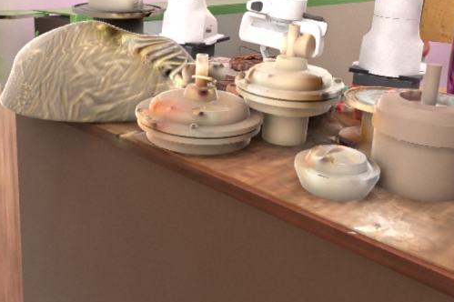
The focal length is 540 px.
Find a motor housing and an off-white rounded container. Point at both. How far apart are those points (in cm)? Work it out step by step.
Motor housing: at (436, 154), depth ≈ 63.6 cm
Off-white rounded container: at (319, 175), depth ≈ 63.4 cm
Difference in the image plane ≈ 14.0 cm
Depth difference = 63.6 - 63.4 = 0.2 cm
Distance = √(difference in the image plane² + depth difference²) = √(14.0² + 0.2²) = 14.0 cm
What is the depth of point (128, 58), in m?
0.881
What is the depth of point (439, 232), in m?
0.579
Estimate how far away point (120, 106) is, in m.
0.880
